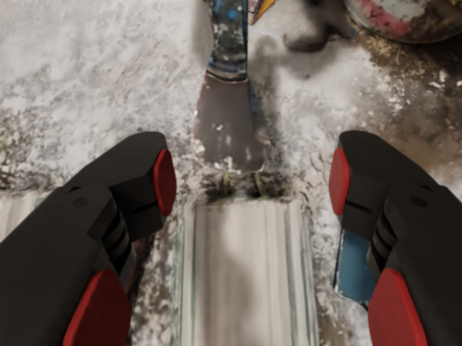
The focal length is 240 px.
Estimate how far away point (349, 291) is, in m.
0.214
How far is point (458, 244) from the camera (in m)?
0.077
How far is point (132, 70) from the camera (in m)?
0.281
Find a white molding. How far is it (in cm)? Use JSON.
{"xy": [257, 265], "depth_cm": 20.2}
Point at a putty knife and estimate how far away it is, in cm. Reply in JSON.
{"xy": [236, 135], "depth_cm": 15.5}
